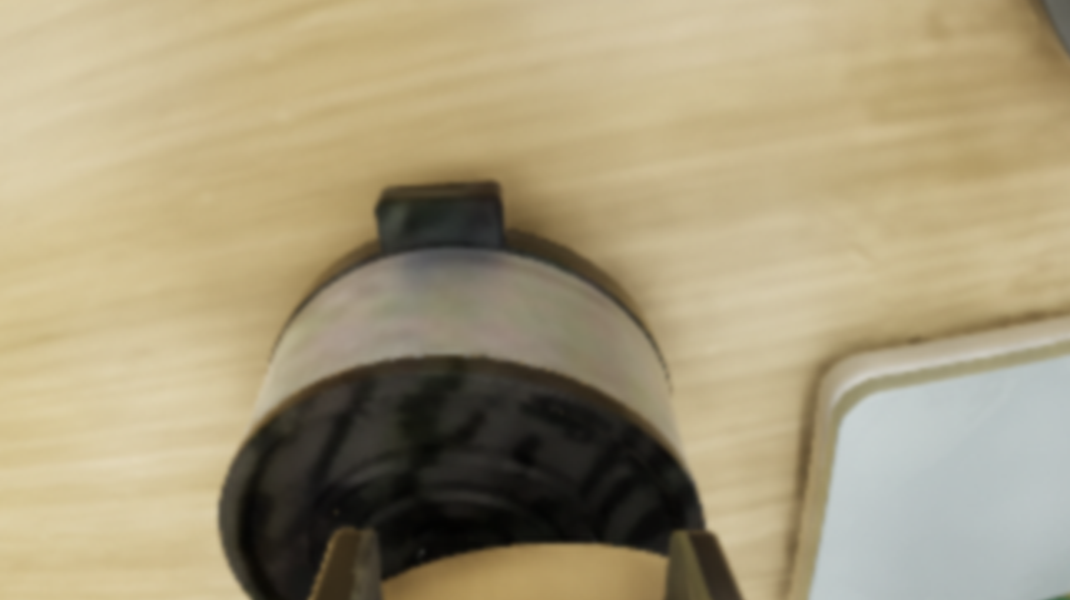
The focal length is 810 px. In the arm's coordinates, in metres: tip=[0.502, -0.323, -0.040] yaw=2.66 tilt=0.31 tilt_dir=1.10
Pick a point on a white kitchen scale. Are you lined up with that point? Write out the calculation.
White kitchen scale: pixel (899, 479)
Spot straight below the gripper: (519, 386)
Offset right in the image ≈ 0.129 m
Offset up in the image ≈ -0.079 m
Image right, in the arm's axes = (cos(yaw), sin(yaw)) = (cos(2.66), sin(2.66)) = (-0.886, 0.463)
Image up, in the arm's axes = (-sin(yaw), cos(yaw)) = (-0.463, -0.886)
Move = offset right × image right + offset up × image up = 0.129 × (-0.886, 0.463) + (-0.079) × (-0.463, -0.886) = (-0.078, 0.130) m
Goal = tip + move = (0.502, -0.323) + (-0.078, 0.130) = (0.424, -0.193) m
Length of the move = √((-0.078)² + 0.130²) = 0.152 m
Lined up (within 0.02 m)? 0.152 ≥ 0.02, so no
